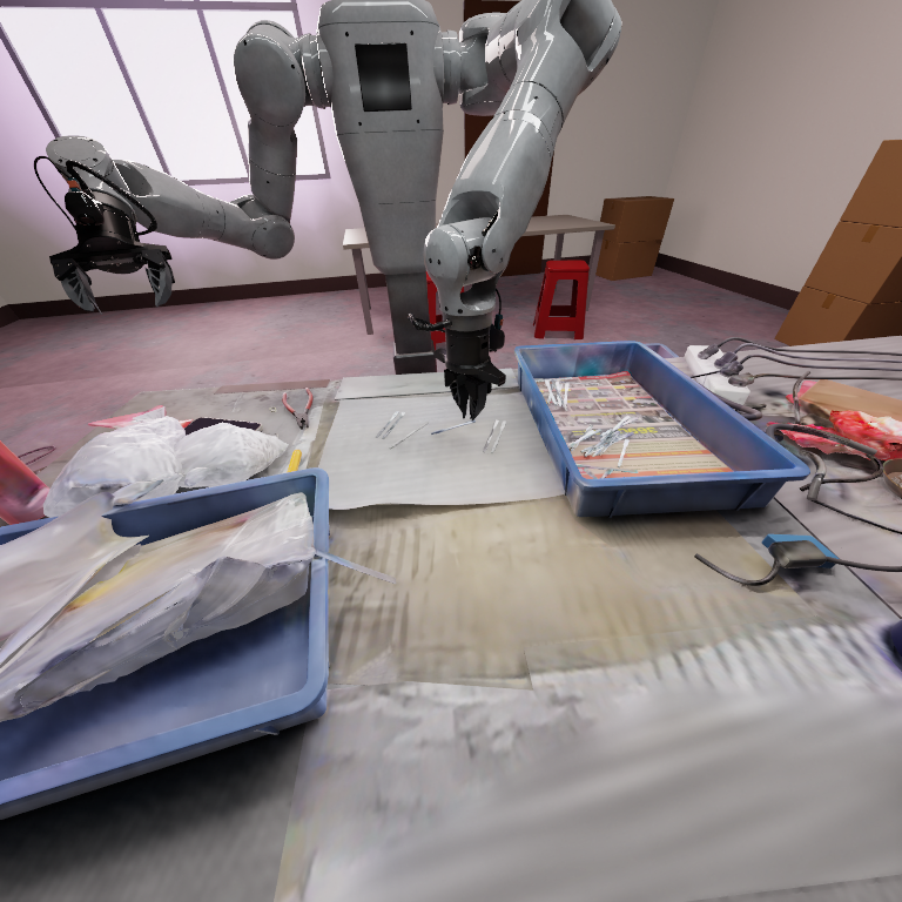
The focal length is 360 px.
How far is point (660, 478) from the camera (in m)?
0.448
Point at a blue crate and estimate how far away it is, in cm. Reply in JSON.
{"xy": [766, 479], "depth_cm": 44.5}
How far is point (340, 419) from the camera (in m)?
0.714
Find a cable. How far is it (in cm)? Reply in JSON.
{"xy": [862, 448], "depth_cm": 53.3}
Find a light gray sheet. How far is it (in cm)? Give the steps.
Location: (418, 473)
Opposite edges: (321, 455), (544, 445)
Size in pixels = √((544 - 321)² + (455 - 445)²) = 223 px
True size ≈ 39.3 cm
Distance from the camera = focal length · true size / size in pixels = 360 · 39.3 / 223 = 63.4 cm
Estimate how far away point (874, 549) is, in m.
0.446
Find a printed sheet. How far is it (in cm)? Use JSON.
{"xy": [667, 445], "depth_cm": 60.6}
